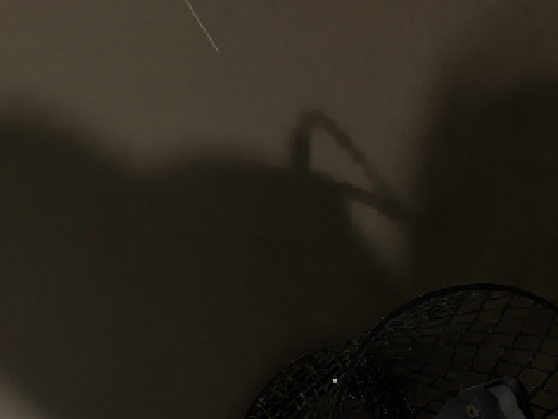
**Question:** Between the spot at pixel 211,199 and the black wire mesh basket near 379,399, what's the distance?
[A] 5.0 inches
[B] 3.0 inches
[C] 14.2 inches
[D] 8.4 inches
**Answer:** A

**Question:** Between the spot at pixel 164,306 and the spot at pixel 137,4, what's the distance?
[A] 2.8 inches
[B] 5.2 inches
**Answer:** B

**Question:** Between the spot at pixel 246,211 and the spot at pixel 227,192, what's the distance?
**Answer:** 0.5 inches

